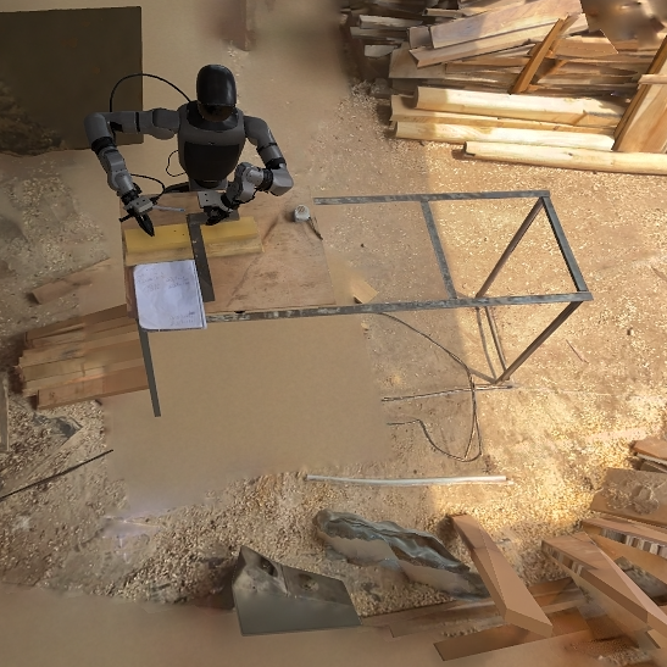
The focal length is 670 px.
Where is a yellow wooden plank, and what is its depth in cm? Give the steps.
Pixel: (135, 245)
Endpoints: (125, 242), (188, 235)
Size in the image = sqrt((188 - 125)^2 + (242 - 235)^2) = 63 px
True size ≈ 18.2 cm
Depth = focal length * true size / size in the image = 670 * 18.2 / 63 = 193.6 cm
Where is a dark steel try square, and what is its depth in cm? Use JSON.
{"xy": [200, 256], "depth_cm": 203.6}
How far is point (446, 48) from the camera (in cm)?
337.2
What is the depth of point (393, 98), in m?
3.611
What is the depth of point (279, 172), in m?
2.056
